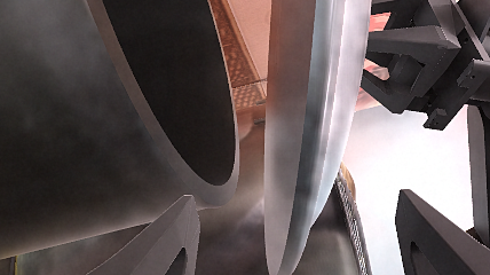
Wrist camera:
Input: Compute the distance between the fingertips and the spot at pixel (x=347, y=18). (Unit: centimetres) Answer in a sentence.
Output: The fingertips are 6.4cm from the spot at pixel (x=347, y=18).
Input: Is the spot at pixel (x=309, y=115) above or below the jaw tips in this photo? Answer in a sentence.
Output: The spot at pixel (x=309, y=115) appears above the jaw tips in the photo.
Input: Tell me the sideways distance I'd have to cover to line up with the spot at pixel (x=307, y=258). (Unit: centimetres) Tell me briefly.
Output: 2.1cm right, more or less.
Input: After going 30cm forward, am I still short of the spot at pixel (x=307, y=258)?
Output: no
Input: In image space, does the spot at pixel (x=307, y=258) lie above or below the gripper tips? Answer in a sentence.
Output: The spot at pixel (x=307, y=258) appears below the gripper tips in the photo.
